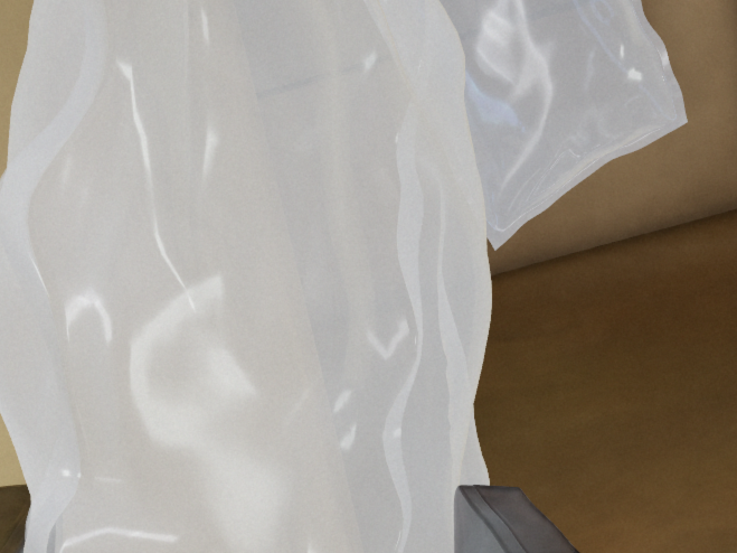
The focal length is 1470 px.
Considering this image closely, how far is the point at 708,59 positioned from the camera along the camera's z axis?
0.603 metres

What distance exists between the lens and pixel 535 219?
0.616 m

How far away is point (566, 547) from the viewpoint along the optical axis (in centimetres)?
13.0

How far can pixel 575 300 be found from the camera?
57.1cm

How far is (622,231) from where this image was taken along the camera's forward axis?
622mm

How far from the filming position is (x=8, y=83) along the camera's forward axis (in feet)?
0.980

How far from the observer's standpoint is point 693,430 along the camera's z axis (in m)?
0.447
